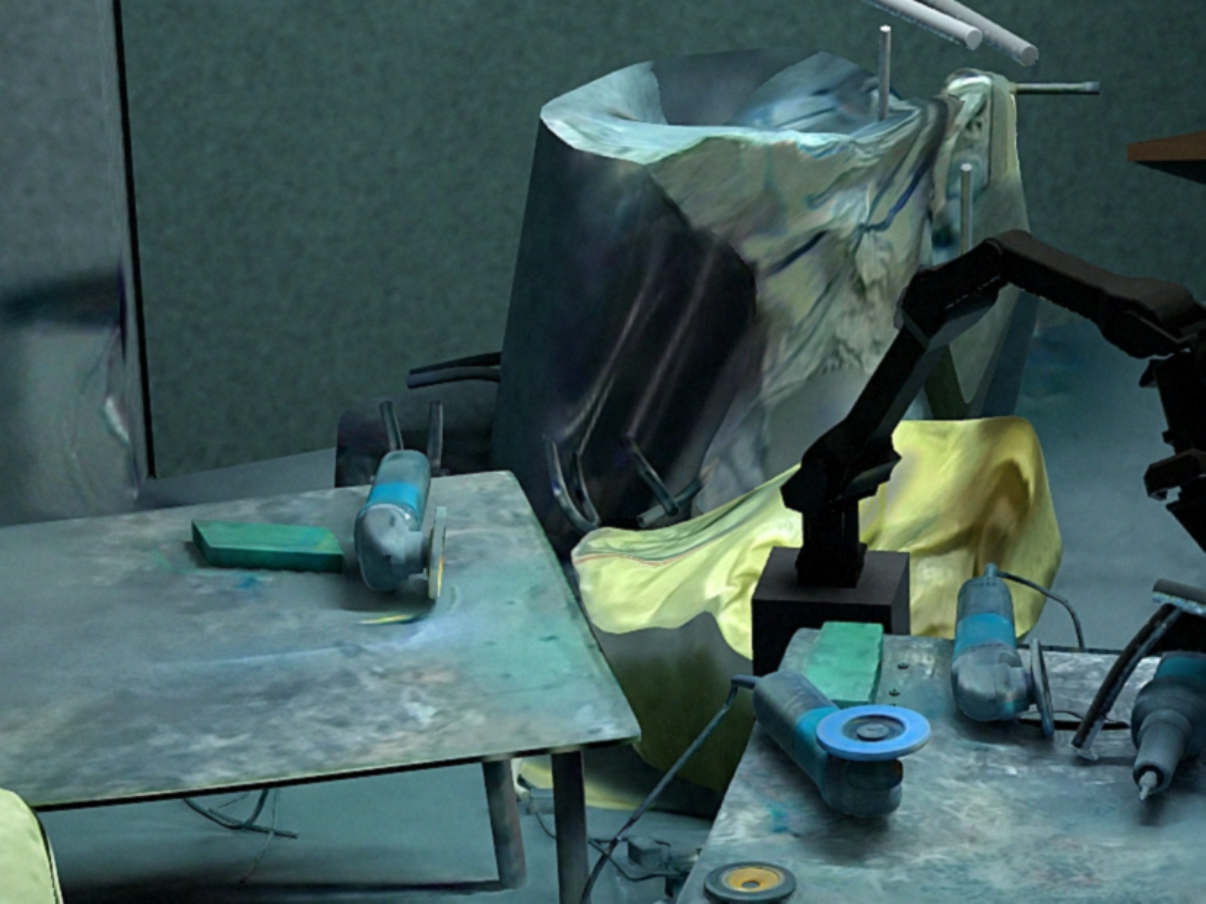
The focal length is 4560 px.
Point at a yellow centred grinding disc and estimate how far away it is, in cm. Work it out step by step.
Pixel: (777, 887)
Opposite edges: (703, 882), (796, 882)
Size in pixels = 796 - 703 = 93 px
Actual size ≈ 7.9 cm
Distance = focal length · actual size / size in pixels = 4560 · 7.9 / 93 = 387.4 cm
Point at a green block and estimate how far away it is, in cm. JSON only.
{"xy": [320, 558], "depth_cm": 445.1}
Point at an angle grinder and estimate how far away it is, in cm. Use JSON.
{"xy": [977, 676], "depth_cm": 418.4}
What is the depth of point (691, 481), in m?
5.249
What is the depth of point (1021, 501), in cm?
475.9
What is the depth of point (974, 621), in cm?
428.6
